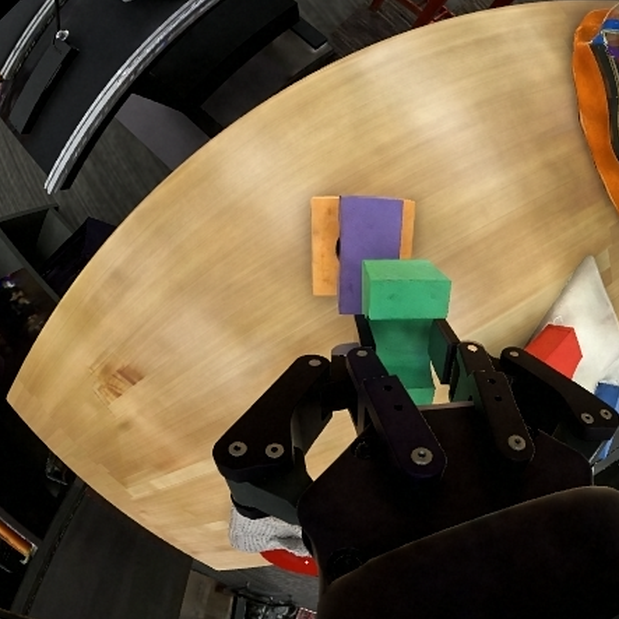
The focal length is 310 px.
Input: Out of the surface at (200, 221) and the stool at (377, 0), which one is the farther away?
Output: Between the surface at (200, 221) and the stool at (377, 0), the more distant from the lens is the stool at (377, 0).
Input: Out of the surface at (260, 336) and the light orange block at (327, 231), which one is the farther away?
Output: Between the surface at (260, 336) and the light orange block at (327, 231), the more distant from the lens is the surface at (260, 336).
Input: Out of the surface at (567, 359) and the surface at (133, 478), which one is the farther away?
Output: Between the surface at (567, 359) and the surface at (133, 478), the more distant from the lens is the surface at (133, 478).
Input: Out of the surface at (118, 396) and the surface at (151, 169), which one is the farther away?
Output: Between the surface at (118, 396) and the surface at (151, 169), the more distant from the lens is the surface at (151, 169).
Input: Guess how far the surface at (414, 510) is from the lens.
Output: Seen from the camera, the surface at (414, 510) lies at a depth of 56 millimetres.
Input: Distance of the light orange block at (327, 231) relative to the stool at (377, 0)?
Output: The segment joining the stool at (377, 0) and the light orange block at (327, 231) has a length of 1232 millimetres.
